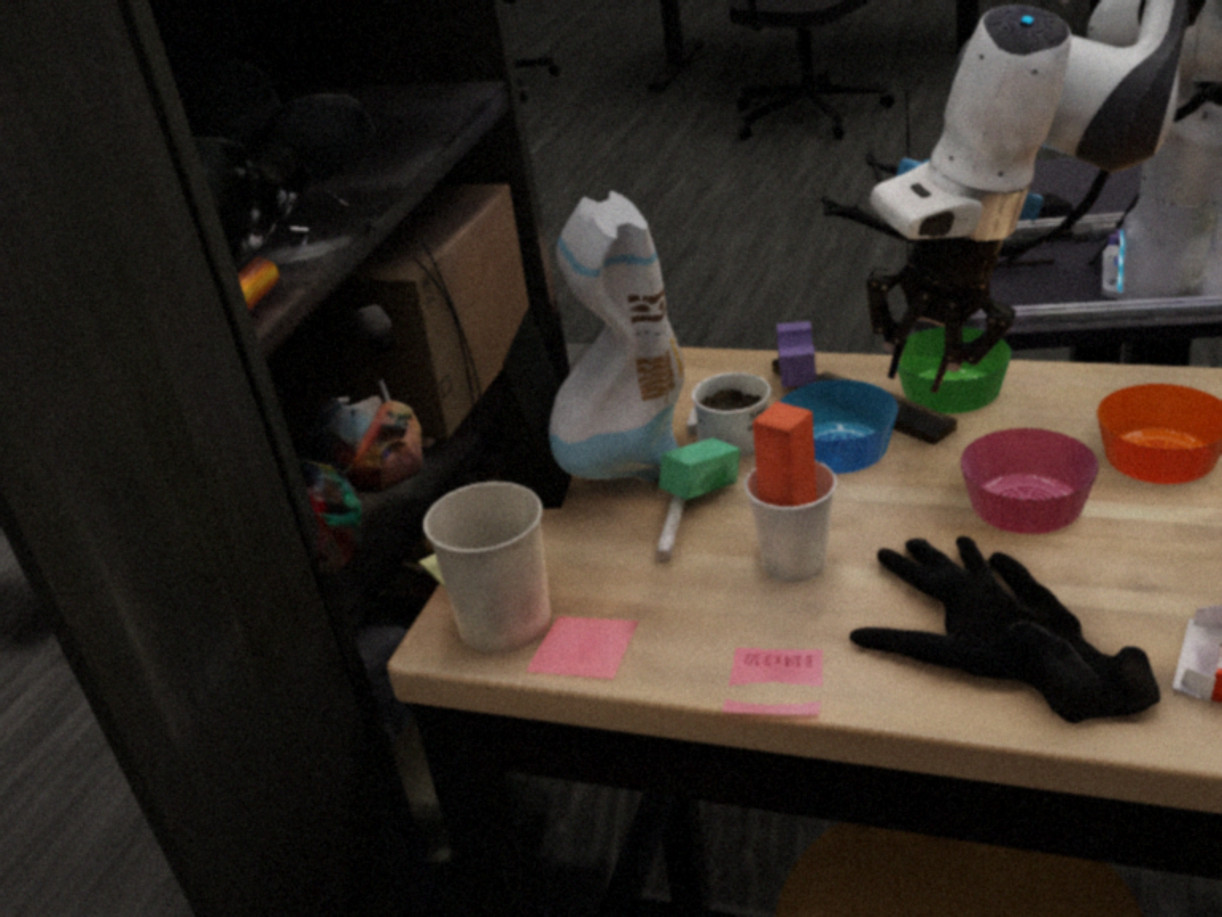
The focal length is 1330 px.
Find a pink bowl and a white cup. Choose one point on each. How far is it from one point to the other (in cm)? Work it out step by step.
Pink bowl: pixel (1057, 476), depth ~ 124.8 cm
White cup: pixel (487, 588), depth ~ 110.0 cm
Difference in the image plane ~ 53.0 cm
Depth difference = 124.8 - 110.0 = 14.8 cm
Total distance = sqrt(difference in the image plane**2 + depth difference**2) = sqrt(53.0**2 + 14.8**2) = 55.0 cm
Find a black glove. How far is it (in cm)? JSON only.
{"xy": [972, 643], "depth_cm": 104.4}
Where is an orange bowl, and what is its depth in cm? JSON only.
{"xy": [1132, 417], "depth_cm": 129.8}
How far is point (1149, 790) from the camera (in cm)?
96.0
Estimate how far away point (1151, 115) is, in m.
1.106
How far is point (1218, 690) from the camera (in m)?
0.987
